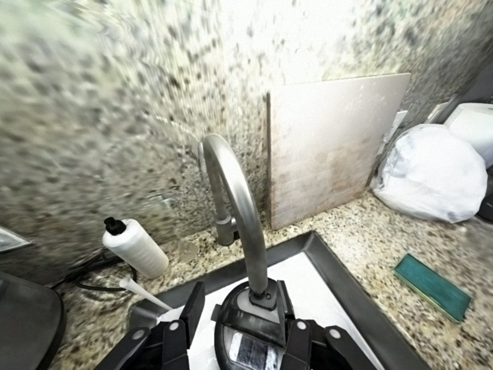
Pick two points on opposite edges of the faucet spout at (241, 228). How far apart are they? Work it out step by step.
True size ~ 17.8 cm
Edges: (214, 133), (260, 292)
Size in the image = sqrt((260 - 214)**2 + (292 - 133)**2) = 166 px
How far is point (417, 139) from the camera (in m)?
0.452
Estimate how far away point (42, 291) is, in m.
0.295
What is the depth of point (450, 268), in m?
0.389
